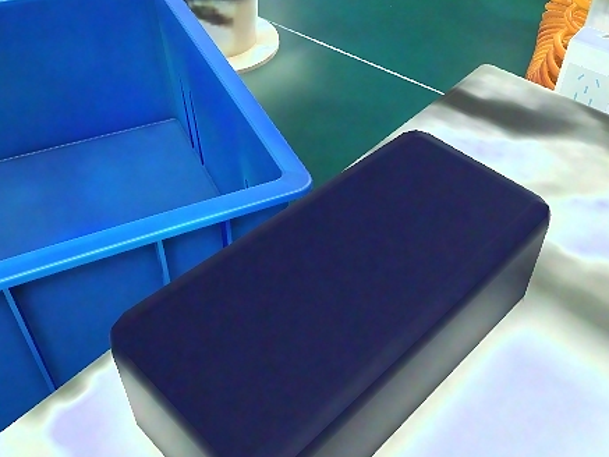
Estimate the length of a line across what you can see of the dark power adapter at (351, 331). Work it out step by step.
Real size ≈ 5.1 cm
Endpoints: (251, 230), (422, 402)
Apparent size = √((422 − 251)² + (402 − 230)²) = 243 px
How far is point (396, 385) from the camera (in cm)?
12.1
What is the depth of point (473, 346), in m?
0.152
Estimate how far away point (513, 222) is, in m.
0.145
